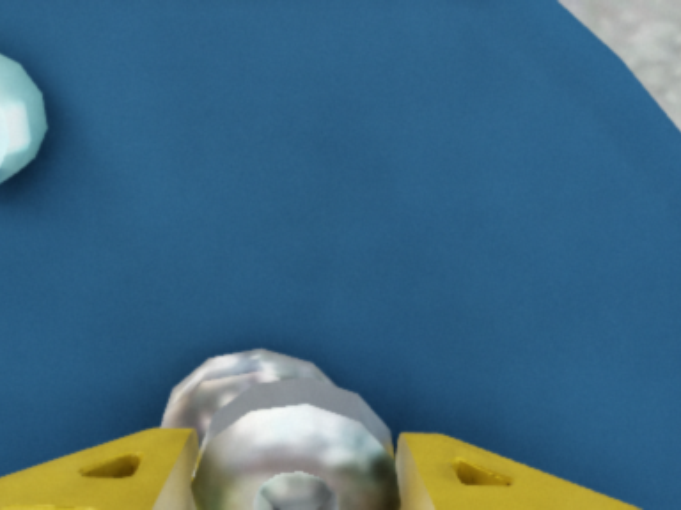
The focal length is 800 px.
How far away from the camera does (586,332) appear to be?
107 mm

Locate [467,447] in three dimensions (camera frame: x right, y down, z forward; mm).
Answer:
(14, 21, 87)

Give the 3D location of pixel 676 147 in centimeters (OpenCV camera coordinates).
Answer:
(4.3, -1.4, 10.4)

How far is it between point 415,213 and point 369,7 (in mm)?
25

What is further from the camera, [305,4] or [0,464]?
[0,464]

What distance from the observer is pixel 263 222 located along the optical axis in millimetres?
100

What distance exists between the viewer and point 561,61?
9.7 cm

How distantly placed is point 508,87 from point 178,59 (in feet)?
0.127

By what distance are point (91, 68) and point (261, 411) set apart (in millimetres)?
44

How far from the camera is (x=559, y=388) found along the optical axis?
0.110 metres

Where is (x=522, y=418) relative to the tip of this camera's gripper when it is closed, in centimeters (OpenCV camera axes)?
(3.0, -0.2, 1.7)

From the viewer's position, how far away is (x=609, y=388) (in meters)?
0.110

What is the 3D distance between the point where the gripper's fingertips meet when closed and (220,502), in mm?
11

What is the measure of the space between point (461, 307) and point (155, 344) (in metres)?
0.041

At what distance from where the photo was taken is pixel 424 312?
4.16 inches

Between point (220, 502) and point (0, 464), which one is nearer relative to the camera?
point (220, 502)

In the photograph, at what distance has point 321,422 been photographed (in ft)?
0.282

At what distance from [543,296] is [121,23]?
0.204 feet

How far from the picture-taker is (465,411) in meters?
0.112

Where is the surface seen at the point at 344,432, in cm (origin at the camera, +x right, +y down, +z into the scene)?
(0.0, 1.9, 8.6)

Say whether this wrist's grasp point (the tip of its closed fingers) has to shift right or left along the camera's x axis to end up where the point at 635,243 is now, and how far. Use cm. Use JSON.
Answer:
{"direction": "right", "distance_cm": 4.2}

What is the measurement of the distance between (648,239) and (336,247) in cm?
3.9

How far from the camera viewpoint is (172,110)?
9.5 cm
